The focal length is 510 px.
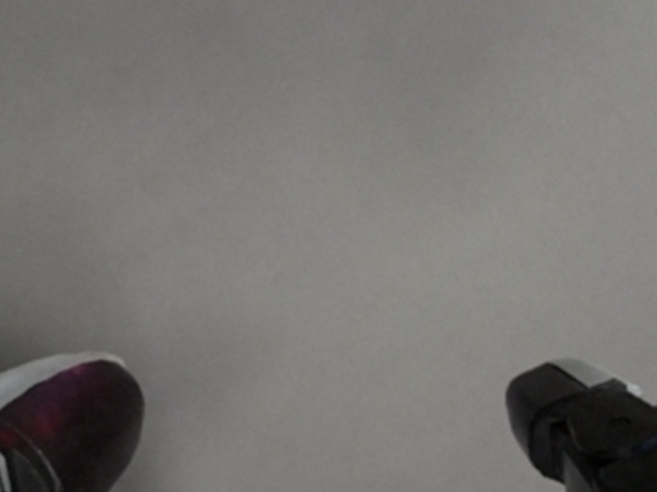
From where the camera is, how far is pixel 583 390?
84 mm

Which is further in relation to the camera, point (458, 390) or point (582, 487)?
point (458, 390)

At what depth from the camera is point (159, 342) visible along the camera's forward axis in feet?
0.705

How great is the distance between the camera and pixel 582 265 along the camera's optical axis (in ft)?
0.993

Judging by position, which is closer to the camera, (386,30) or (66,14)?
(66,14)

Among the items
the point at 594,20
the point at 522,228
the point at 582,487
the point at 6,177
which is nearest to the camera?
the point at 582,487

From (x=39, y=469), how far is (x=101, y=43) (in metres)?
0.198

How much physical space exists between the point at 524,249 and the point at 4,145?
0.917 ft

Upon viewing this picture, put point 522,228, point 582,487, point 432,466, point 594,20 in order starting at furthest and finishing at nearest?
point 594,20
point 522,228
point 432,466
point 582,487

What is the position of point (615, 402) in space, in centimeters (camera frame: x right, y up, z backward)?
(4.9, -2.8, -7.5)

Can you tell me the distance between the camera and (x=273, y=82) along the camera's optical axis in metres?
0.233

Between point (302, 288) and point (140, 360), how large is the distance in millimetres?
82

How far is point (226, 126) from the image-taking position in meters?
0.225

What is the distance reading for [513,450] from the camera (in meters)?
0.283

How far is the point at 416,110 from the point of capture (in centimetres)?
26.0

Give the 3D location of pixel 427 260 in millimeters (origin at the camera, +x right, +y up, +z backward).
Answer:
(51, -8, -261)

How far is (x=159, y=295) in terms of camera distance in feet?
0.706

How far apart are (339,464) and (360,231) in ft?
0.392

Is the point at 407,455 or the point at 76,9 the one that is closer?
the point at 76,9

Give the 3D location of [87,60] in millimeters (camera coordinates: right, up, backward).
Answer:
(-111, 82, -202)

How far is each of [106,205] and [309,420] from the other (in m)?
0.138

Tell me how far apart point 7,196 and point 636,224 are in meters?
0.390

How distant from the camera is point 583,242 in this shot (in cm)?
30.3
